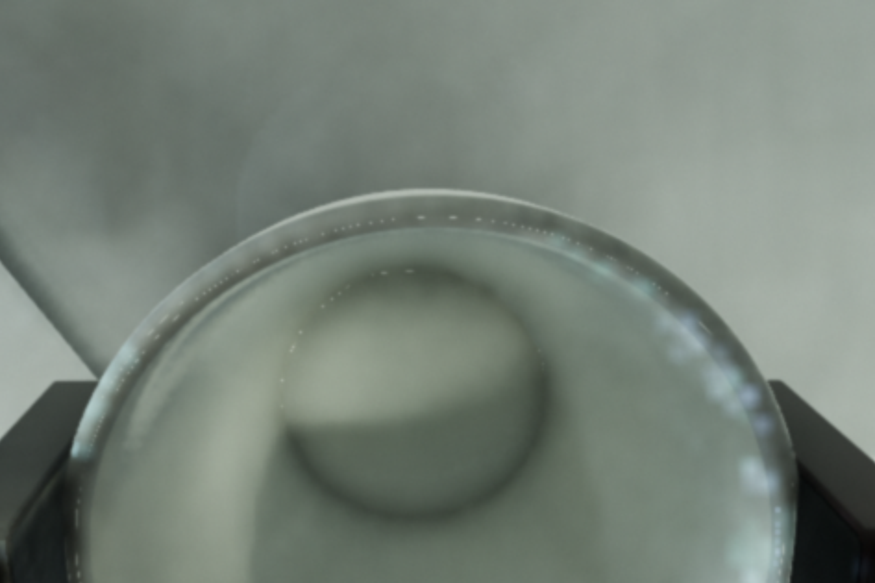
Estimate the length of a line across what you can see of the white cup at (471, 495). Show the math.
True span: about 6.1 cm
Edge pixels: (61, 495), (798, 495)
Span in pixels = 798 - 61 = 737 px
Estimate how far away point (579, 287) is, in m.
0.107
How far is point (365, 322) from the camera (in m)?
0.129
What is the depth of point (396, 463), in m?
0.134
